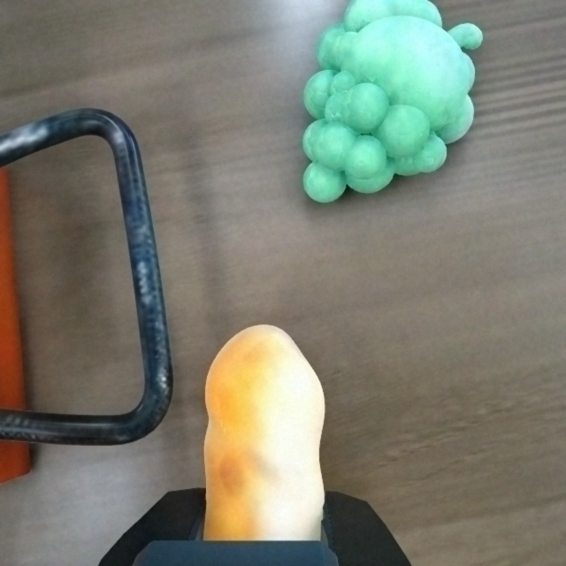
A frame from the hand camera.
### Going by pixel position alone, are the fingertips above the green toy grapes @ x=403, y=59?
No.

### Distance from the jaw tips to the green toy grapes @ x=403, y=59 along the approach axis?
Around 3.8cm forward.

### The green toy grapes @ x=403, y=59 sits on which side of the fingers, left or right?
Going by the photo, right.

